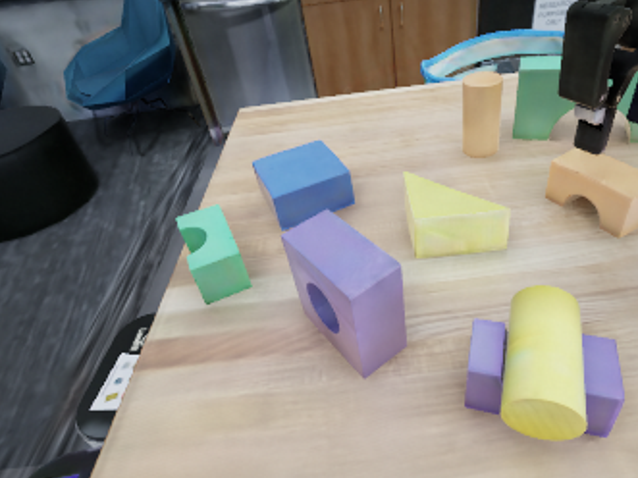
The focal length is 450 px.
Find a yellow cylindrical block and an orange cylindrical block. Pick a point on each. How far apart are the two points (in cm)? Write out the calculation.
Yellow cylindrical block: pixel (554, 374), depth ≈ 21.2 cm
Orange cylindrical block: pixel (480, 133), depth ≈ 45.1 cm
Offset across the image ≈ 17.3 cm
Depth offset = 45.1 − 21.2 = 23.9 cm
Straight-line distance = √(offset across the image² + depth offset²) = √(17.3² + 23.9²) = 29.5 cm
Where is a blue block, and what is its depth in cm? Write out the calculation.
Position in the image: (301, 180)
Edge pixels: (264, 197), (346, 166)
Apparent size = √((346 − 264)² + (197 − 166)²) = 88 px
Actual size ≈ 8.0 cm
Distance from the camera = focal length × actual size ÷ apparent size = 450 × 8.0 ÷ 88 = 40.9 cm
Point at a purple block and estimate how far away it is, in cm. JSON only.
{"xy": [365, 297], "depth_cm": 24.3}
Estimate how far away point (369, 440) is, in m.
0.26
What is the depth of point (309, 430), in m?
0.26
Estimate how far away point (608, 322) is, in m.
0.30
